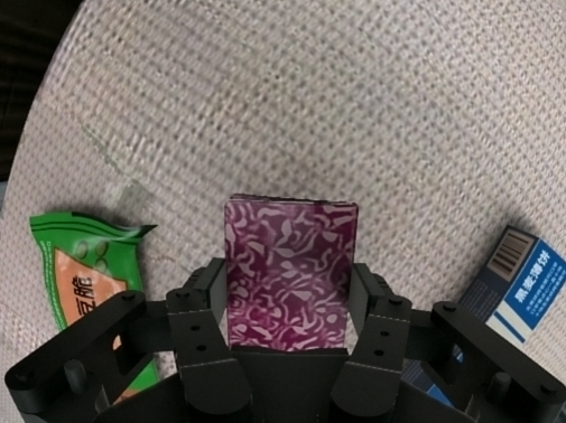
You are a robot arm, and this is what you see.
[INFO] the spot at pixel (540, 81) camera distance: 197 millimetres
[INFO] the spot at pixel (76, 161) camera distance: 233 millimetres
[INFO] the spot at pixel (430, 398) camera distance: 60 millimetres
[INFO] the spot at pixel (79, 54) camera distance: 217 millimetres
